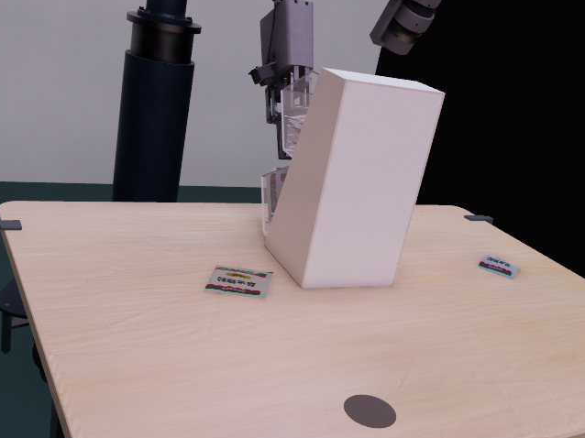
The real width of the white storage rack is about 16.2 cm.
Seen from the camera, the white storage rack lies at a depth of 75.0 cm.
